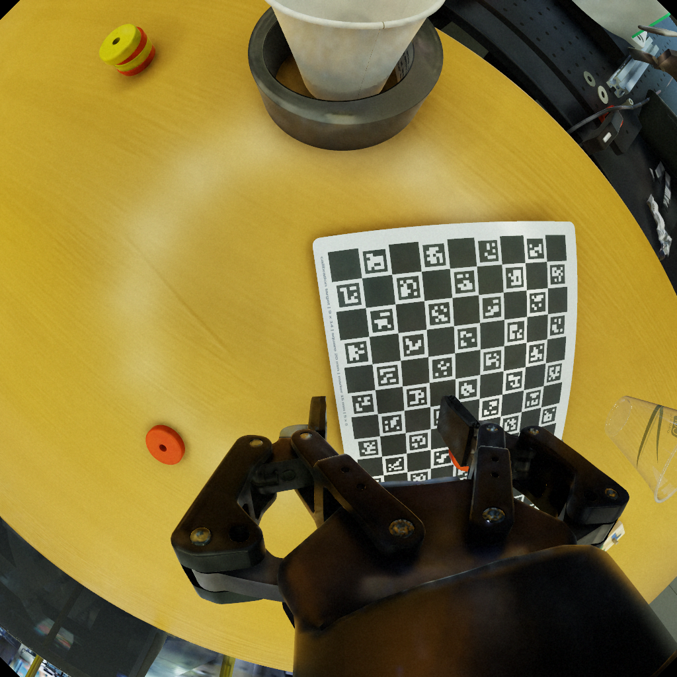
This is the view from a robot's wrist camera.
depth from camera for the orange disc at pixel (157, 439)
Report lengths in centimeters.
23.4 cm.

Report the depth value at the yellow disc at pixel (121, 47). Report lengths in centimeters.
12.8 cm.

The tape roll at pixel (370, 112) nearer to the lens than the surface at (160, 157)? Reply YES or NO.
YES.

